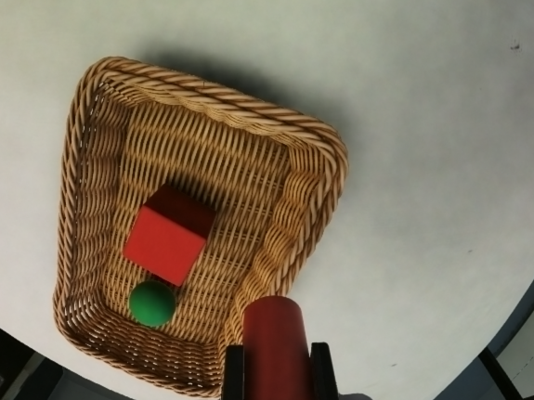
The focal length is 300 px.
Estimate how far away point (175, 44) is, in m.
0.231
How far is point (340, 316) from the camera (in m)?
0.288
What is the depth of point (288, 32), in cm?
22.6
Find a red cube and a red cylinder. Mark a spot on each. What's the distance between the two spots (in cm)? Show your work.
Red cube: pixel (152, 242), depth ≈ 19.9 cm
Red cylinder: pixel (283, 398), depth ≈ 7.7 cm
Difference in the image plane ≈ 8.3 cm
Depth difference = 19.9 - 7.7 = 12.2 cm
Straight-line distance = sqrt(difference in the image plane^2 + depth difference^2) = sqrt(8.3^2 + 12.2^2) = 14.8 cm
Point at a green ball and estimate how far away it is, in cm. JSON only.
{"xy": [154, 310], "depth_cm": 22.5}
